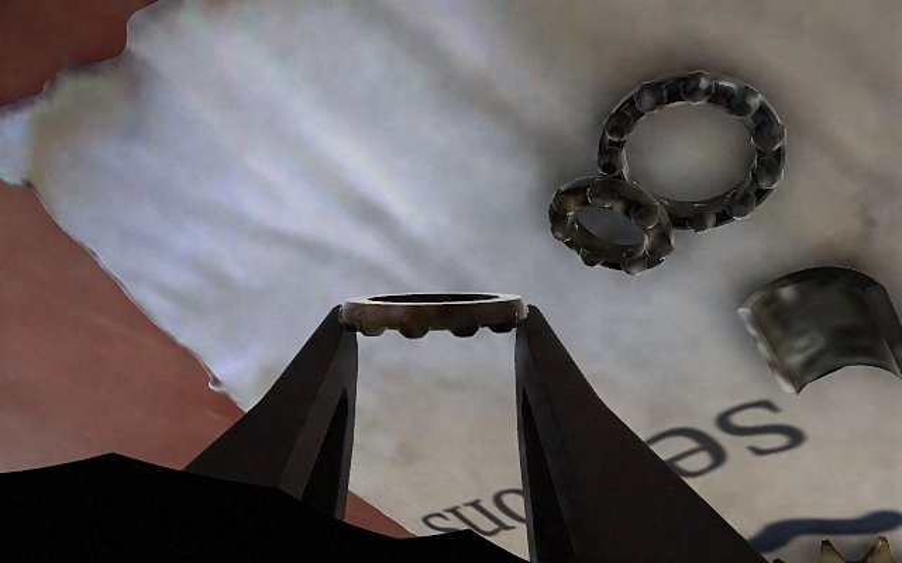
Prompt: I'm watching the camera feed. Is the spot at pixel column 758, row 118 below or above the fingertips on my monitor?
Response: above

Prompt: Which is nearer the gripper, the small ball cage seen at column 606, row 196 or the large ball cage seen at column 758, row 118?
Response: the small ball cage

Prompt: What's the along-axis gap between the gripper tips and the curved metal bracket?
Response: 0.9 cm

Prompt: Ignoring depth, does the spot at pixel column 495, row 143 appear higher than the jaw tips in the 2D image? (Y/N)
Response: Y

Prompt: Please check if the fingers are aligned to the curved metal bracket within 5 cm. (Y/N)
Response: N

